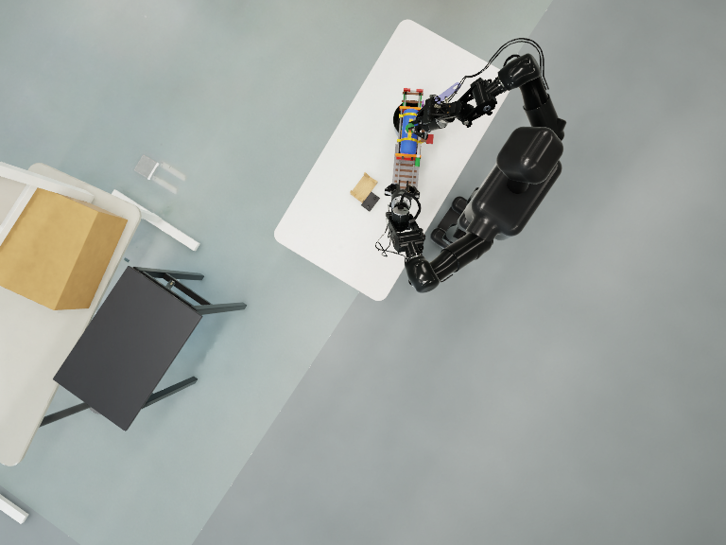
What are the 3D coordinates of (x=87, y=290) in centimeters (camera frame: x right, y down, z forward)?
(-126.6, 8.5, 218.6)

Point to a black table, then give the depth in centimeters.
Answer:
(128,353), 214.6 centimeters

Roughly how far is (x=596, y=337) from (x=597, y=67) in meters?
1.64

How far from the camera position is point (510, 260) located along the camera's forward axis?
2880 mm

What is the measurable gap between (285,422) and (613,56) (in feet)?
9.82

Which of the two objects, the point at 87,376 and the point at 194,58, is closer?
the point at 87,376

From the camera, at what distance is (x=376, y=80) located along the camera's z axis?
220.2 centimetres

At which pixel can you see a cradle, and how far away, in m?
[367,201], 2.176 m

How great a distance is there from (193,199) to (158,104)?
25.69 inches

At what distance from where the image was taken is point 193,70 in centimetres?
302.6

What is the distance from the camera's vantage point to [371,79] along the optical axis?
7.230 ft

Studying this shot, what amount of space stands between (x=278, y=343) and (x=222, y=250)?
0.68 m

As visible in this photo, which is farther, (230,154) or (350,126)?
(230,154)

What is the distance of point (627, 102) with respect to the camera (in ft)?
9.46

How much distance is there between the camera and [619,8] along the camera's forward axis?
2909 mm

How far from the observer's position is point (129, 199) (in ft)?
9.73

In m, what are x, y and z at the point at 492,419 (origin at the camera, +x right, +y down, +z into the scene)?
(0.772, 0.880, 2.847)

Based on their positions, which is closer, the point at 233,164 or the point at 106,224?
the point at 106,224

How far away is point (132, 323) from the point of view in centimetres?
215.1
